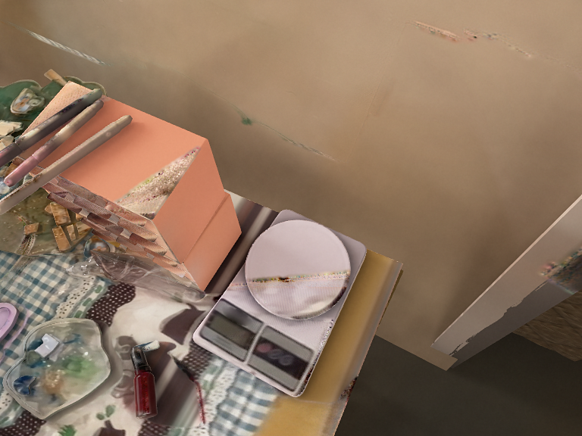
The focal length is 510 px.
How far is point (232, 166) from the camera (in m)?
1.080
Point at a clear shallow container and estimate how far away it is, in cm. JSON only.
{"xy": [86, 371], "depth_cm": 64.2}
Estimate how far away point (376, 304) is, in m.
0.672
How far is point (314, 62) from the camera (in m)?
0.745
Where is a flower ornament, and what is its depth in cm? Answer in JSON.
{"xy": [29, 97], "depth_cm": 83.3}
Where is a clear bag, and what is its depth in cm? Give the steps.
Pixel: (161, 278)
Opposite edges: (94, 258), (200, 289)
Apparent span = sqrt((200 - 94)^2 + (289 - 258)^2) = 110 px
True span ≈ 15.4 cm
Distance = focal length * true span / apparent span = 510 * 15.4 / 110 = 71.4 cm
